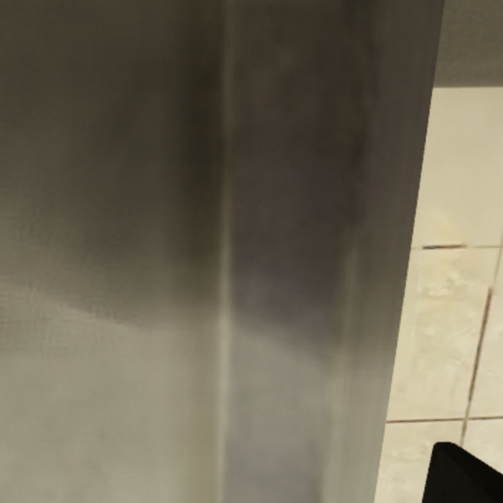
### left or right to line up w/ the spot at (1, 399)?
Left.

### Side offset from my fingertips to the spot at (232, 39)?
Right 0.7 cm.

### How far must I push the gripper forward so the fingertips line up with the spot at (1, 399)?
4.0 cm.

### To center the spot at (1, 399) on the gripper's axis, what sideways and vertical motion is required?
Left 4.2 cm, down 1.6 cm.

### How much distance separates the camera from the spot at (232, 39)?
12.8 cm.

